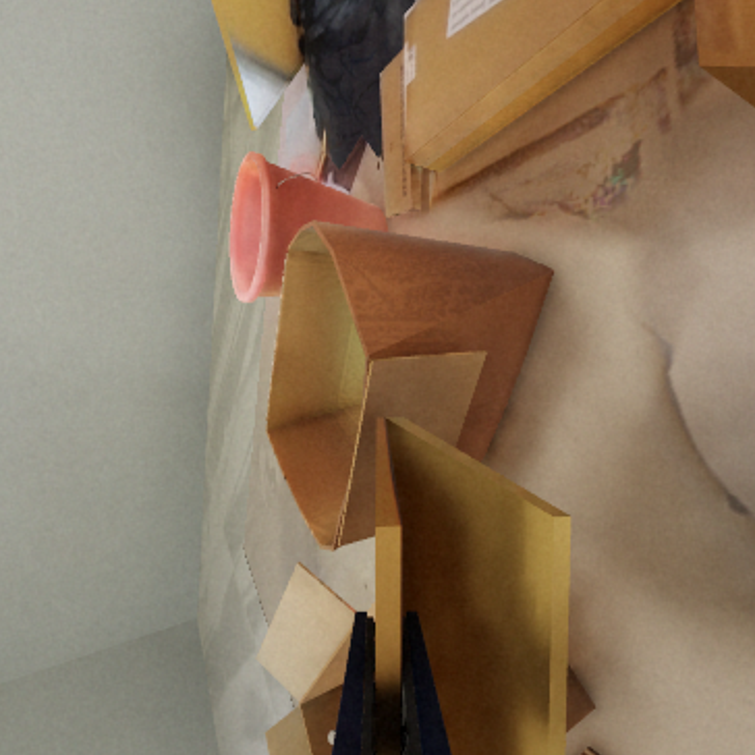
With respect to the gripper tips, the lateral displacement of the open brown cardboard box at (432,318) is 5cm to the right.
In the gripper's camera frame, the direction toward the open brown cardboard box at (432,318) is up.
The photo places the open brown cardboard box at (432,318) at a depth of 38cm.
